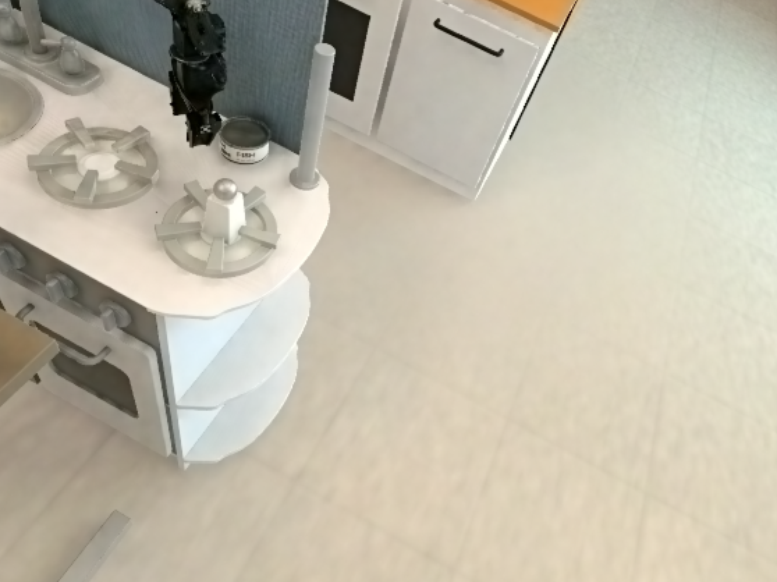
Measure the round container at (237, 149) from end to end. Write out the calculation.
Physical size ≈ 6.2 cm
Edge pixels: (220, 140), (270, 140)
Size in the image = 270 - 220 = 50 px
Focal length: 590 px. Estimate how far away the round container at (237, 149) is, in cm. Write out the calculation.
Distance from the camera = focal length · physical size / size in the image = 590 · 6.2 / 50 = 73.2 cm
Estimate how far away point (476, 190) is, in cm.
156.5
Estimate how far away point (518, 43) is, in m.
1.25
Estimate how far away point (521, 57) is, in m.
1.26
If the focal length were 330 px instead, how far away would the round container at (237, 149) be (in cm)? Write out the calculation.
Distance from the camera = focal length · physical size / size in the image = 330 · 6.2 / 50 = 40.9 cm
